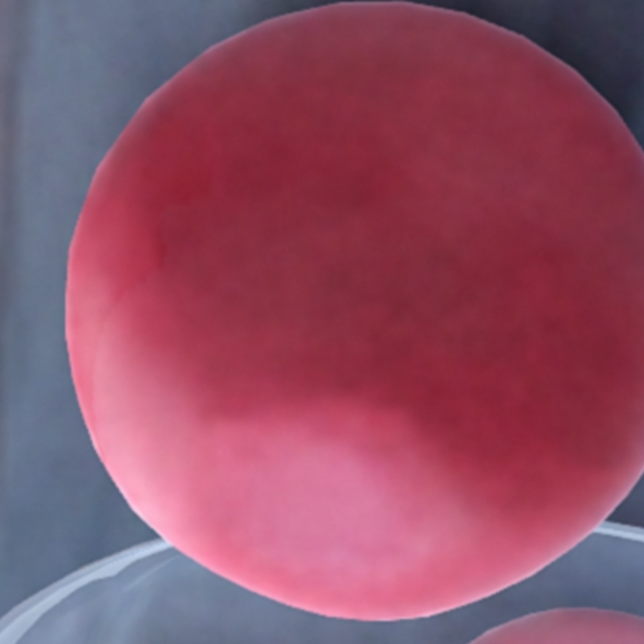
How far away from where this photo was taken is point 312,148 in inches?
4.82

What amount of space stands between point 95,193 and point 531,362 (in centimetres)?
4.5

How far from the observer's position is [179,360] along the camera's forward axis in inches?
4.88

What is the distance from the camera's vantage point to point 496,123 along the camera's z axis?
0.124 meters

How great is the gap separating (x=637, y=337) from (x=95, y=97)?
76 mm

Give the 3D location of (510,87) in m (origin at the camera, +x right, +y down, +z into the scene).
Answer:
(0.017, -0.021, 0.127)

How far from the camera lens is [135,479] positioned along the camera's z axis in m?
0.135

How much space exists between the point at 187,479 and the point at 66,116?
62 millimetres

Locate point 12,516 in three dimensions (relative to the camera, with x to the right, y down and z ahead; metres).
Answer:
(-0.046, 0.029, 0.215)

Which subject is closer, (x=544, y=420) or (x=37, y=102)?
(x=544, y=420)

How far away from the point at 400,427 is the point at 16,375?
3.63 inches

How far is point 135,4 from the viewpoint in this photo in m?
0.164

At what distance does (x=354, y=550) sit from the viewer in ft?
0.424

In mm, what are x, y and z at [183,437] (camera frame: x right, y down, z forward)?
(-12, 10, 127)

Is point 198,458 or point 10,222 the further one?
point 10,222

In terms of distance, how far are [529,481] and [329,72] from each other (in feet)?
0.130

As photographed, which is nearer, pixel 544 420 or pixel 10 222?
pixel 544 420

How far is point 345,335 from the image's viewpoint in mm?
118

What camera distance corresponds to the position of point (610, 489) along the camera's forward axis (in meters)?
0.132

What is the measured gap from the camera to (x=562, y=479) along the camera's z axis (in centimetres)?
12.6
